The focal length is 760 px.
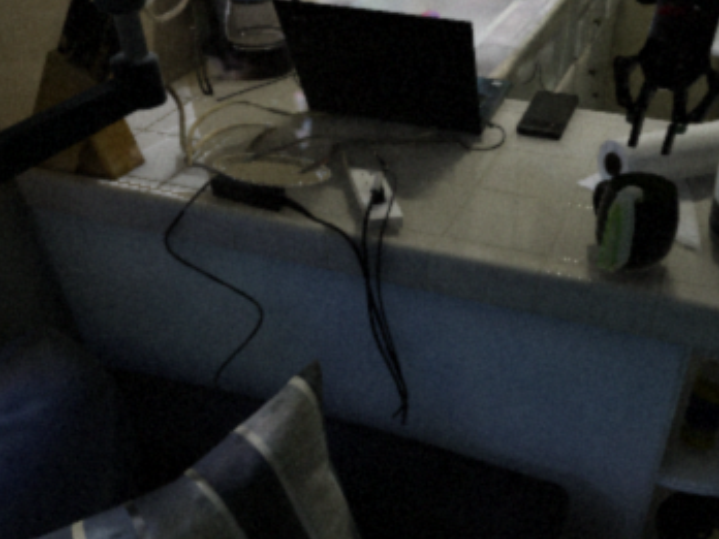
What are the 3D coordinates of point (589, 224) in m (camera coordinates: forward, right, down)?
(1.089, 0.337, -0.064)

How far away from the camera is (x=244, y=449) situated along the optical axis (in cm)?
91.9

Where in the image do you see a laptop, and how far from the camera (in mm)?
(418, 48), 1239 mm

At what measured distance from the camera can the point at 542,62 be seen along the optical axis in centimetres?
201.0

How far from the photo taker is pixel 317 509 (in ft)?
3.161

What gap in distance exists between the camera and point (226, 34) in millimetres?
1629

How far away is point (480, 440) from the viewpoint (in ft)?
3.945

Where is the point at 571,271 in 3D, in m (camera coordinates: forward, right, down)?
(0.983, 0.280, 0.004)

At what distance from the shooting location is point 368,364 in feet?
3.998

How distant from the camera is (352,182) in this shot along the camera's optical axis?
118.8 cm

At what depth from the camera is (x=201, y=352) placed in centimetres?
138.4

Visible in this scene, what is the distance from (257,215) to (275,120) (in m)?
0.352
